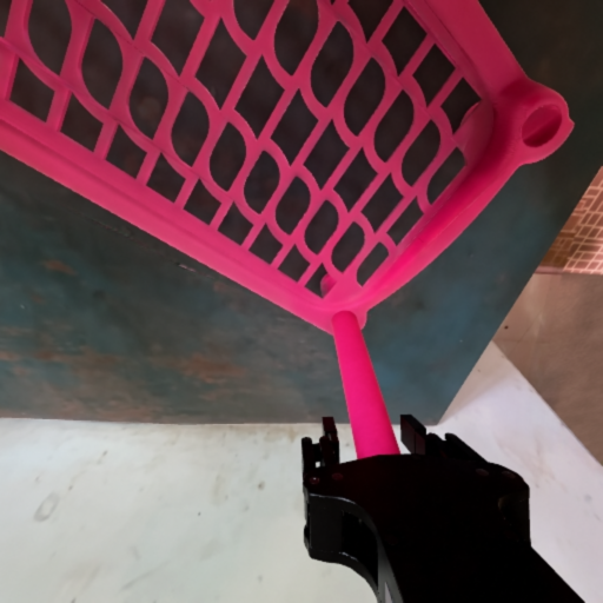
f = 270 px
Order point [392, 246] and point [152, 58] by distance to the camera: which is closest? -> point [152, 58]
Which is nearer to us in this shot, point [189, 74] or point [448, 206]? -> point [189, 74]
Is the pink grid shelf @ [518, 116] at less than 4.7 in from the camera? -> No
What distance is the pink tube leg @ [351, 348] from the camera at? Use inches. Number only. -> 8.7
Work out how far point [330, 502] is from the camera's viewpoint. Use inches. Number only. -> 3.9
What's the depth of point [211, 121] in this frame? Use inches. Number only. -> 7.5
